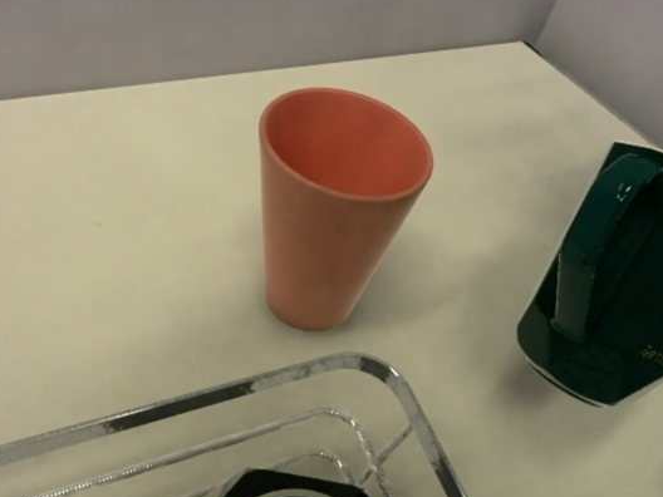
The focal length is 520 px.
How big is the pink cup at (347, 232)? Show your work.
Real size ≈ 12.8 cm
Edges: (344, 90), (350, 311)
Size in pixels = √((350 - 344)² + (311 - 90)²) = 221 px
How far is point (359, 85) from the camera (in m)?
0.536
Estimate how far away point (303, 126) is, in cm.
28.6
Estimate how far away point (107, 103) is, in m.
0.419
